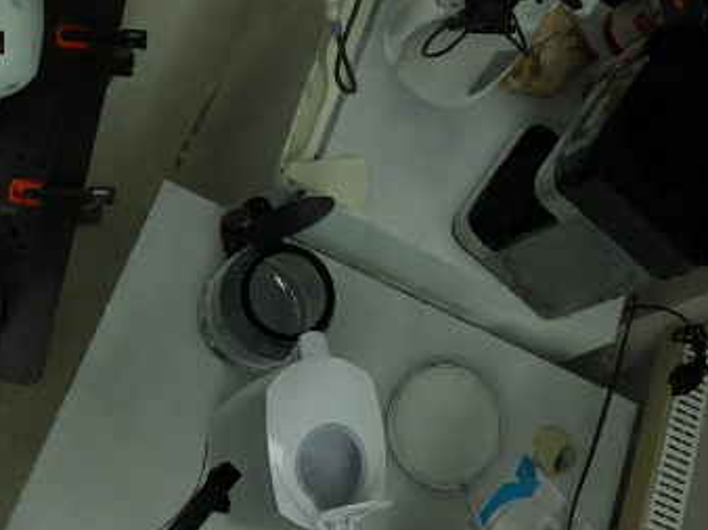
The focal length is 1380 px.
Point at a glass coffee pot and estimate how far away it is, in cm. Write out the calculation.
Location: (246, 336)
Edges: (266, 197), (266, 370)
Size in pixels = 370 - 197 = 173 px
Actual size ~ 21.4 cm
Depth = focal length * actual size / size in pixels = 1380 * 21.4 / 173 = 170.7 cm
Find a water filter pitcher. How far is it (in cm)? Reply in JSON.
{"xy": [231, 428], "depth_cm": 161.4}
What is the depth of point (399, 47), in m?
1.713
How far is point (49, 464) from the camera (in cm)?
163.1
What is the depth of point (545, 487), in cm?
190.0
